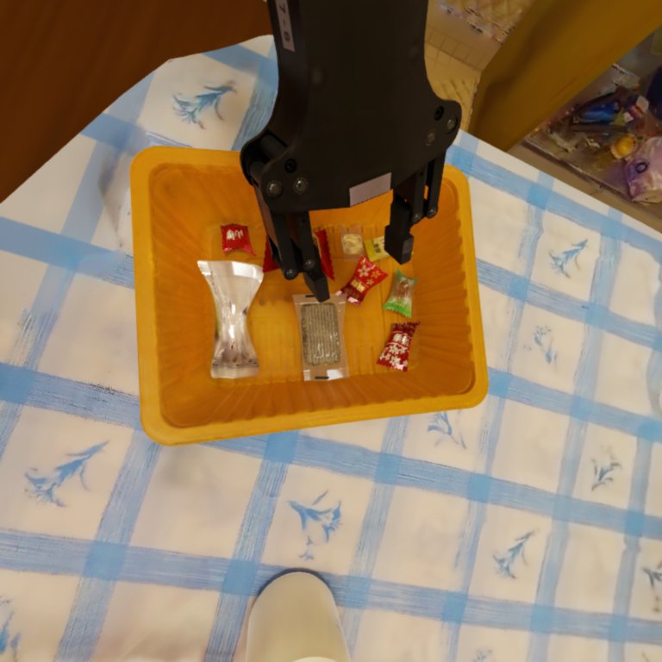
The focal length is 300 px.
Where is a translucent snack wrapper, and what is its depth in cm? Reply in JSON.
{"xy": [239, 279], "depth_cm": 26.2}
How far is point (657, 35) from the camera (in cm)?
63.7
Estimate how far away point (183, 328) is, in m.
0.238
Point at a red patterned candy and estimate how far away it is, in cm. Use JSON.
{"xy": [393, 349], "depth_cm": 29.7}
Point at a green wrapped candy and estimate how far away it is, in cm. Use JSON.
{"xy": [401, 293], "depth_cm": 29.8}
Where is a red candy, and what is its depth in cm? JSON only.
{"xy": [371, 274], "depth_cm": 29.2}
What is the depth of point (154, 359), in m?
0.206
